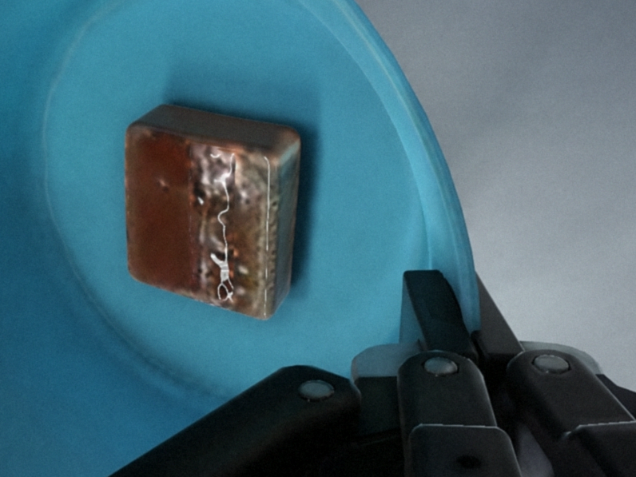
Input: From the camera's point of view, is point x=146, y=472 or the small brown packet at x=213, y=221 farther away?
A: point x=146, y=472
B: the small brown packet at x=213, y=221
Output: B
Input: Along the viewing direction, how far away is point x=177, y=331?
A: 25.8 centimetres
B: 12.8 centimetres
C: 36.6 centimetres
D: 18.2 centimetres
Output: A
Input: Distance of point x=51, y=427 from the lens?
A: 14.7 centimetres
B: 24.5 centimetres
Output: B
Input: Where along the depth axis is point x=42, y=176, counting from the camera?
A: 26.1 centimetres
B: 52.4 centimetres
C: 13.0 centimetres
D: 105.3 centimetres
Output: A
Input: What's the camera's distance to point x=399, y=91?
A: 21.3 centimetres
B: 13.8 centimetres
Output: B
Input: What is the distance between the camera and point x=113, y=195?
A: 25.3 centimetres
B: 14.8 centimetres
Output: A
